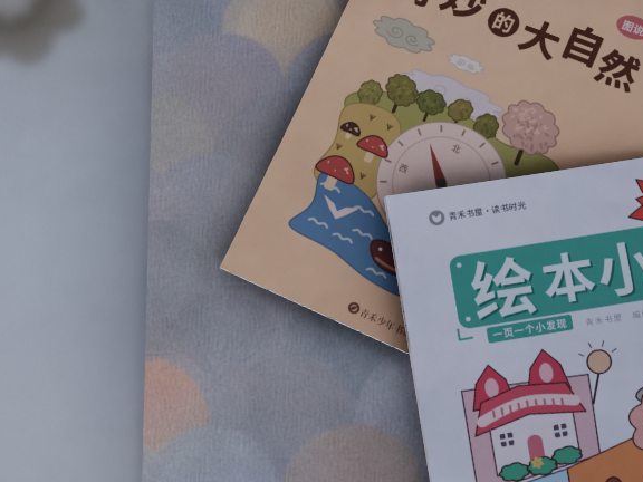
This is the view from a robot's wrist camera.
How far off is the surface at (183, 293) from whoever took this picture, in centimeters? 40.1 centimeters.
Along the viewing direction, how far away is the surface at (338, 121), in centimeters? 39.9 centimeters.
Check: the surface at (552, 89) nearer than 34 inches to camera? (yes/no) Yes.
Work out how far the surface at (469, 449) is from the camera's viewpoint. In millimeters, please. 364 millimeters.
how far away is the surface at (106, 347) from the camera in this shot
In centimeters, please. 39.9 centimeters.
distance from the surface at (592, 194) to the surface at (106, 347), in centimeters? 24.9 centimeters.
